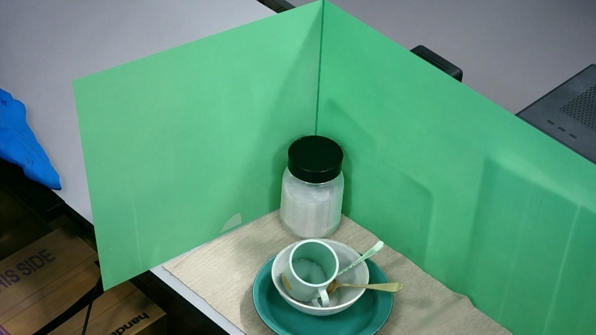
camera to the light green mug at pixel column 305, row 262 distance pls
Close to 2.32 m.
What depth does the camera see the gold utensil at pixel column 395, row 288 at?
I'd say 2.22 m.
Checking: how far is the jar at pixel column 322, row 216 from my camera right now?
2.40 m, roughly.
